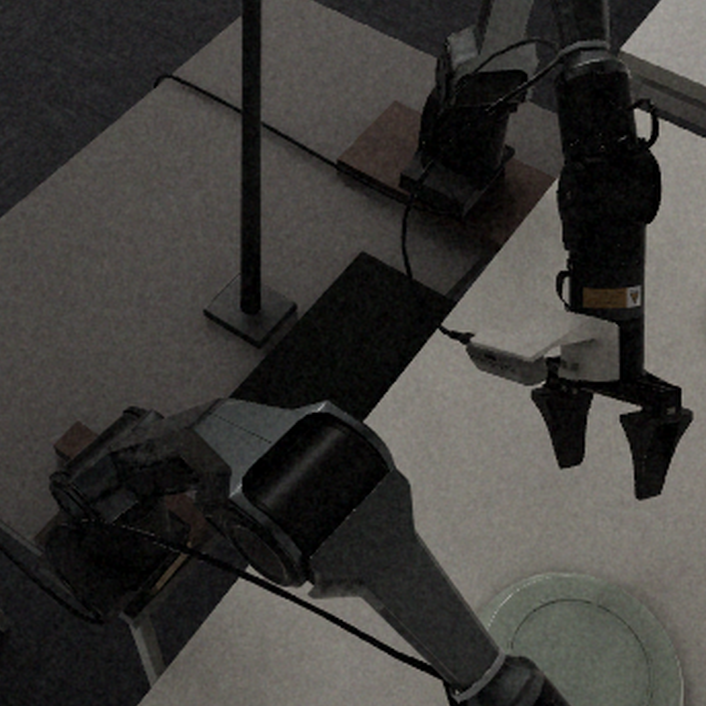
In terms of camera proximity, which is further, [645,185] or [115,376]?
[115,376]

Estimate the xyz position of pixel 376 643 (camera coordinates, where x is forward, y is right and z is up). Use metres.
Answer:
(0.656, 0.014, -0.178)

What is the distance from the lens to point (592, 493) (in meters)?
1.032

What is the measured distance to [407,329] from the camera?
117.8 cm

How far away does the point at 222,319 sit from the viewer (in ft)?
3.818

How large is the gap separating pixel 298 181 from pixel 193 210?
0.134 meters

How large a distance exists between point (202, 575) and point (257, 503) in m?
1.189

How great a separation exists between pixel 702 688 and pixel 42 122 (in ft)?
6.173

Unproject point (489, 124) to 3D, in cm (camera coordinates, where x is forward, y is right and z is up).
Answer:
(117.4, 14.8, 24.9)

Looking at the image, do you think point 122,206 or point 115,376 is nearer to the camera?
point 115,376

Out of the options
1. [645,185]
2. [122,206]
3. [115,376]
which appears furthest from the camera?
[122,206]

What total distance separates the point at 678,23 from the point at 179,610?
3.728 ft

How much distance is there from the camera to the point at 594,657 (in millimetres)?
916

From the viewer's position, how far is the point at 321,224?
126.4 centimetres

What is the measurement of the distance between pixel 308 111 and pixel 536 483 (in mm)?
598

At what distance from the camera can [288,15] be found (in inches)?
58.32

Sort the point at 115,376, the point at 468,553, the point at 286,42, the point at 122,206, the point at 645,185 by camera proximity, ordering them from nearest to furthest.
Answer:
the point at 645,185, the point at 468,553, the point at 115,376, the point at 122,206, the point at 286,42

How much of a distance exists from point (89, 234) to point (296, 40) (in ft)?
1.396

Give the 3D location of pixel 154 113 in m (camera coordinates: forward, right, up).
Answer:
(1.359, -0.254, 0.306)

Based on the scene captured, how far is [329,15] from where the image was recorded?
1.485m

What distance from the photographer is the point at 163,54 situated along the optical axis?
2466 millimetres

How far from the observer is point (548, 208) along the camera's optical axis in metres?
1.241
